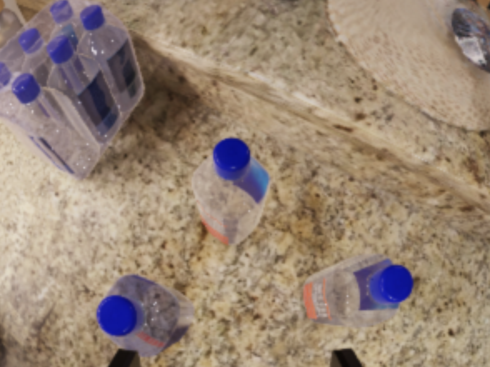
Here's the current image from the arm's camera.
Input: What forward distance along the gripper's axis separates the fingertips from the blue capped water bottle at (234, 199)?
Output: 15.1 cm.
Input: How far should the end effector advance along its axis to be level with the spot at (272, 207)?
Output: 29.7 cm.
Input: My fingers vs the blue capped water bottle at (234, 199): how far apart, left to right?
Output: 0.3 cm left.
Input: Tell me if the tool tip is pointed at the spot at (272, 207) with no more than 3 cm of miss. Answer yes or no.
Output: No.
Input: the spot at (260, 357) less than 10 cm from the end effector fingertips
Answer yes or no.
Output: No.
